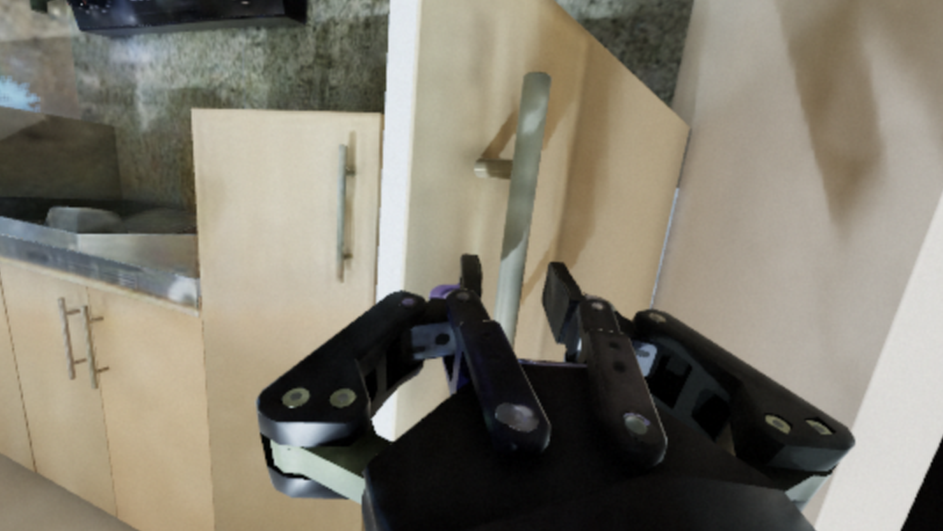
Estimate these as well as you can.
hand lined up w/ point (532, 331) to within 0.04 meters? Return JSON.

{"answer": false}

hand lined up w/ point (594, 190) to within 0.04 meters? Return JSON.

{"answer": false}

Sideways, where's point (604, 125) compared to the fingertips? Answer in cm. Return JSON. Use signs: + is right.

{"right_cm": 8.2}

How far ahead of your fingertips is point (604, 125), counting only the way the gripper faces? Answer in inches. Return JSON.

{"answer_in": 5.3}

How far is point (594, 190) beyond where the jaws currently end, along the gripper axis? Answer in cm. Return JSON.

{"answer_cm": 12.6}

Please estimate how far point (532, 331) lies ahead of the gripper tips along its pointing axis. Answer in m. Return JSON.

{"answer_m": 0.060}

